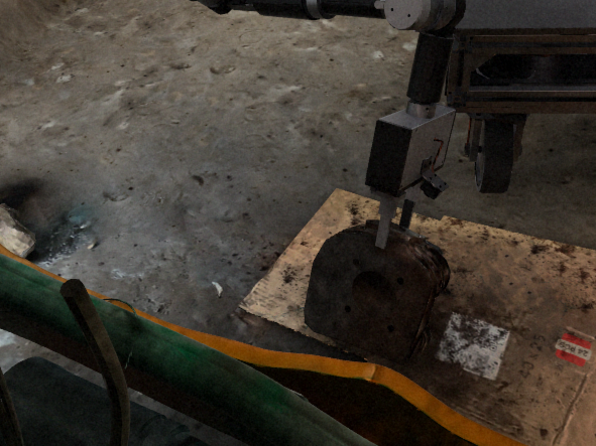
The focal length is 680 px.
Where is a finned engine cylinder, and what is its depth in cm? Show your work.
Location: (387, 293)
Endpoints: (354, 346), (400, 225)
Size in pixels = √((400 − 354)² + (346 − 225)²) = 129 px
Actual size ≈ 17.7 cm
Depth = focal length × actual size ÷ size in pixels = 680 × 17.7 ÷ 129 = 93.3 cm
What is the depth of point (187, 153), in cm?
135.7
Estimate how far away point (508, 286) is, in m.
1.05
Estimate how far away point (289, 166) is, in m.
1.31
